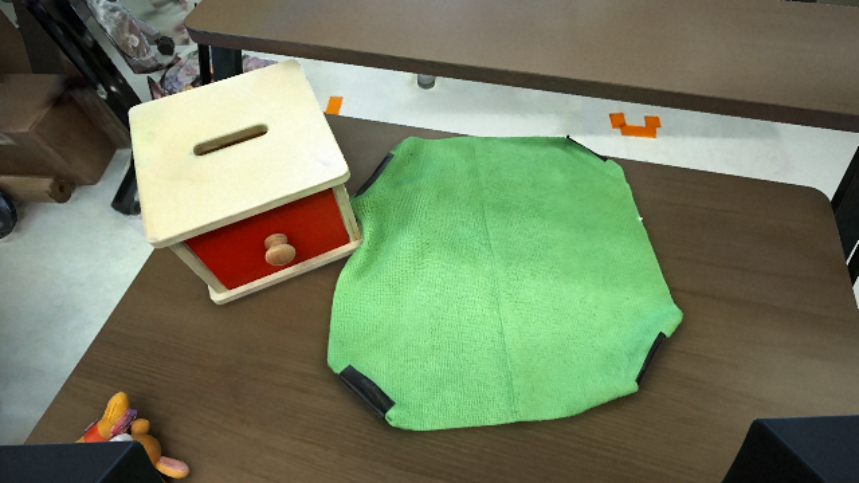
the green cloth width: 29.1 centimeters.
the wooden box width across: 14.8 centimeters.
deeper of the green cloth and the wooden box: The green cloth.
